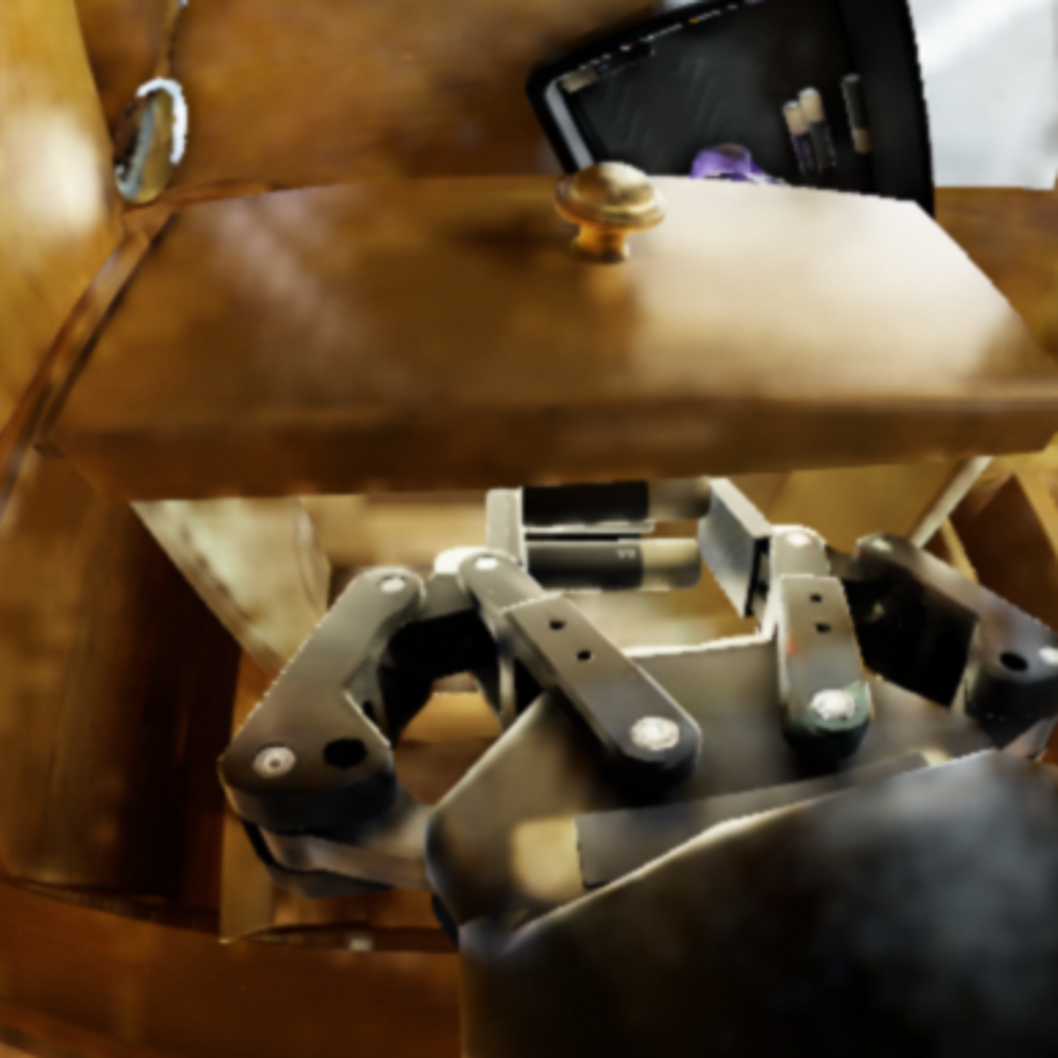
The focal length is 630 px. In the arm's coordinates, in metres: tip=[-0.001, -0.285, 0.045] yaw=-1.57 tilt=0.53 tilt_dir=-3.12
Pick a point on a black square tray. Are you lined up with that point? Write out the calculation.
Black square tray: at (647, 105)
Going straight down, the gripper lands at: (593, 437)
Offset right in the image ≈ 0.049 m
Offset up in the image ≈ 0.047 m
Image right, in the arm's axes = (cos(yaw), sin(yaw)) = (cos(-1.57), sin(-1.57)) = (0.001, -1.000)
Image up, in the arm's axes = (-sin(yaw), cos(yaw)) = (1.000, 0.001)
Move = offset right · image right + offset up · image up = 0.049 · (0.001, -1.000) + 0.047 · (1.000, 0.001) = (0.047, -0.049) m
New position = tip + move = (-0.001, -0.285) + (0.047, -0.049) = (0.046, -0.334) m
Length of the move = √(0.047² + (-0.049)²) = 0.068 m
Lined up (within 0.02 m)? 0.068 ≥ 0.02, so no
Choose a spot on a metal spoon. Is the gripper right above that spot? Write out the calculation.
Metal spoon: at (141, 125)
Going straight down, the gripper lands at: (593, 437)
Offset right in the image ≈ -0.201 m
Offset up in the image ≈ 0.058 m
Image right, in the arm's axes = (cos(yaw), sin(yaw)) = (cos(-1.57), sin(-1.57)) = (0.001, -1.000)
Image up, in the arm's axes = (-sin(yaw), cos(yaw)) = (1.000, 0.001)
Move = offset right · image right + offset up · image up = -0.201 · (0.001, -1.000) + 0.058 · (1.000, 0.001) = (0.058, 0.201) m
New position = tip + move = (-0.001, -0.285) + (0.058, 0.201) = (0.057, -0.084) m
Length of the move = √(0.058² + 0.201²) = 0.209 m
Lined up (within 0.02 m)? 0.209 ≥ 0.02, so no
